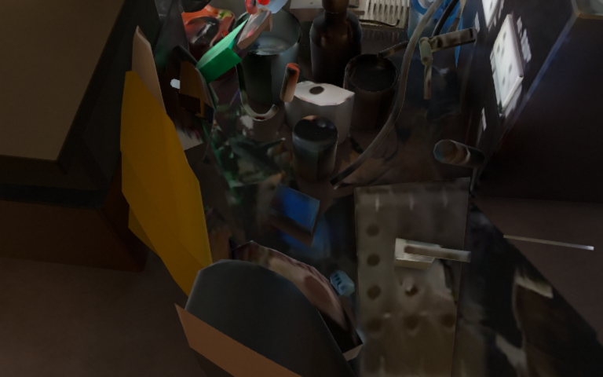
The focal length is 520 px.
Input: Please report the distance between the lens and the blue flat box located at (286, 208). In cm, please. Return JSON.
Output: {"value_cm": 57.0}
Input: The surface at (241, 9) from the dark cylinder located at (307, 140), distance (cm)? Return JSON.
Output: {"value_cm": 21.8}
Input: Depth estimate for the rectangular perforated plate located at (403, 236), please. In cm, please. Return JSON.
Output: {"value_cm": 56.5}
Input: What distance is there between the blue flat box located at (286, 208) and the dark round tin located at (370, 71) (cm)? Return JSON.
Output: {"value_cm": 19.3}
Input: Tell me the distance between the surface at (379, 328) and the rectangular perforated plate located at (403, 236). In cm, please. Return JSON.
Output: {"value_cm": 10.3}
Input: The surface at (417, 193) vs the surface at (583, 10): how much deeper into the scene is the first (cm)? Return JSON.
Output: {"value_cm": 21.1}
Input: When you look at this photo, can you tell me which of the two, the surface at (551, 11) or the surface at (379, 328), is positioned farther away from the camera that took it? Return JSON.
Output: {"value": "surface at (379, 328)"}
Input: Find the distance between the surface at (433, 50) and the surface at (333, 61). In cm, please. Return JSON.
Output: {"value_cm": 11.9}
